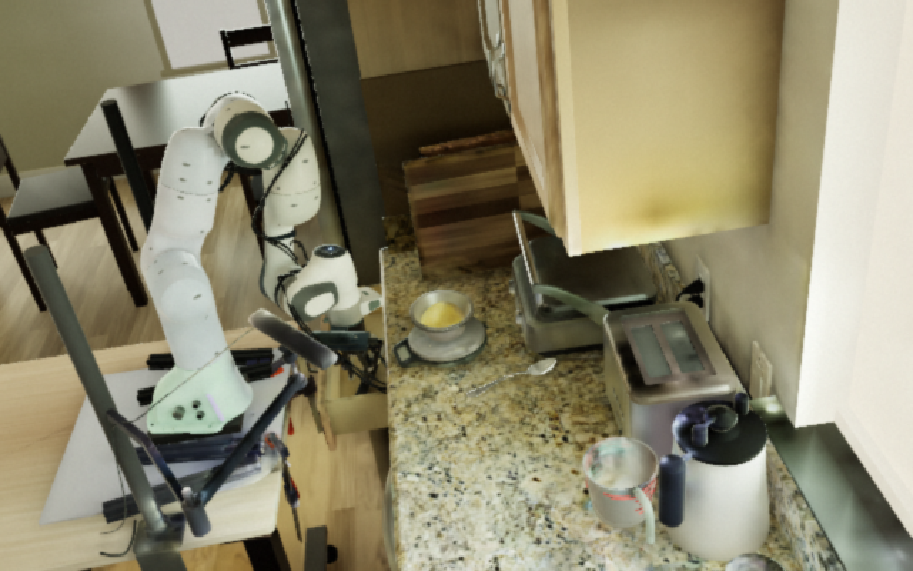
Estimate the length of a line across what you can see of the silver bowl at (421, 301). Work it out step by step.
Physical span ≈ 13.5 cm
Edge pixels: (410, 309), (473, 309)
Span in pixels = 473 - 410 = 63 px
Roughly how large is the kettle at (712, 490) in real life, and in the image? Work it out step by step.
Physical span ≈ 25.0 cm
Edge pixels: (710, 399), (715, 560)
Span in pixels = sqrt((715 - 710)^2 + (560 - 399)^2) = 161 px
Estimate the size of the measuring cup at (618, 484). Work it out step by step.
Physical span ≈ 14.8 cm
Edge pixels: (616, 528), (622, 436)
Span in pixels = sqrt((622 - 616)^2 + (528 - 436)^2) = 92 px
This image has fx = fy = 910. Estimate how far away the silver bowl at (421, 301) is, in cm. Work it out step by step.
Depth = focal length * physical span / span in pixels = 910 * 13.5 / 63 = 195.0 cm
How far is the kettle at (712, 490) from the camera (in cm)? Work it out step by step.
Depth = focal length * physical span / span in pixels = 910 * 25.0 / 161 = 141.3 cm
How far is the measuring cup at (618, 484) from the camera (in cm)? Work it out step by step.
Depth = focal length * physical span / span in pixels = 910 * 14.8 / 92 = 146.4 cm
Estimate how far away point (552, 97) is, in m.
1.234
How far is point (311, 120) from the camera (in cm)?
217.0
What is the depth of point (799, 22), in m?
1.146
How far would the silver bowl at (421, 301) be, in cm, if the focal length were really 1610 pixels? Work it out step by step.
Depth = focal length * physical span / span in pixels = 1610 * 13.5 / 63 = 345.0 cm
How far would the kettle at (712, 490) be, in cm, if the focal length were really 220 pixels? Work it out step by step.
Depth = focal length * physical span / span in pixels = 220 * 25.0 / 161 = 34.2 cm
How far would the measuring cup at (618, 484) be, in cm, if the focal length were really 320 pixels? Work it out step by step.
Depth = focal length * physical span / span in pixels = 320 * 14.8 / 92 = 51.5 cm
